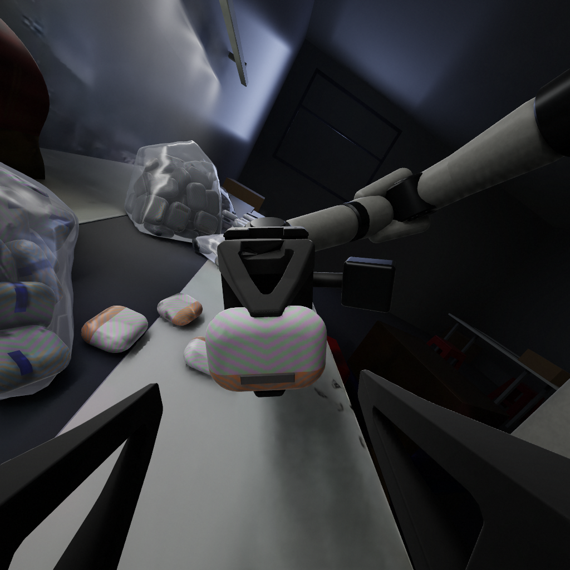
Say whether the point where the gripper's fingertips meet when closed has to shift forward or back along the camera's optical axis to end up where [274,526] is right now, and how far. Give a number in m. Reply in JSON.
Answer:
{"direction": "forward", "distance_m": 0.086}

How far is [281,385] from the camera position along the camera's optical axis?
0.443ft

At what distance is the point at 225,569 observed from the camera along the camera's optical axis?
16.2cm

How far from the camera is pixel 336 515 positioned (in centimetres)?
23.0

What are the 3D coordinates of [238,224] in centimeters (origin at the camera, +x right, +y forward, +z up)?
(-15.3, 87.0, 19.8)

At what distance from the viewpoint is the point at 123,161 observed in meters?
1.086

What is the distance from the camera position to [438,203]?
422 mm

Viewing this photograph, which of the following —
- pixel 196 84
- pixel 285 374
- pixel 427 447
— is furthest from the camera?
pixel 196 84

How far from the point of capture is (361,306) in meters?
0.229

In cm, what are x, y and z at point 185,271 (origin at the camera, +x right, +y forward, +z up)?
(-18.9, 50.1, 2.6)

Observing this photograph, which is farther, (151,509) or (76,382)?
(76,382)

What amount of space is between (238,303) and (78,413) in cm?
14.1

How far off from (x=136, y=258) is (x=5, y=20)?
1.727ft

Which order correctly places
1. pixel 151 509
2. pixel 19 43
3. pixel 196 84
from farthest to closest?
1. pixel 196 84
2. pixel 19 43
3. pixel 151 509

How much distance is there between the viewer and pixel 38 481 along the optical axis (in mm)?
51

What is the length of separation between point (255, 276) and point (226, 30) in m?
1.796

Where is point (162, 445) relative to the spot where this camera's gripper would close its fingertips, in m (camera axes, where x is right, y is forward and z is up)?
(-0.085, 0.095, -0.081)

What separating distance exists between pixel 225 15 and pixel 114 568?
5.129 ft

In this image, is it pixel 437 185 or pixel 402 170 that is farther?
pixel 402 170

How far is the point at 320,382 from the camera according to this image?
40.5 centimetres

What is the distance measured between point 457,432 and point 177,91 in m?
1.574

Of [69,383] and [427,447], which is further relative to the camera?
[69,383]

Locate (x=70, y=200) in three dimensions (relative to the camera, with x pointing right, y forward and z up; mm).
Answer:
(-411, 509, 163)

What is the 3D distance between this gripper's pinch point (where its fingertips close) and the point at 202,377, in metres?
0.204

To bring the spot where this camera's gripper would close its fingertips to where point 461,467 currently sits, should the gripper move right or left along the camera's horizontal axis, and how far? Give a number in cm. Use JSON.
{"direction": "right", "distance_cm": 4.7}

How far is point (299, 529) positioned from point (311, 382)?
0.153m

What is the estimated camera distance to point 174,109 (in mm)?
1280
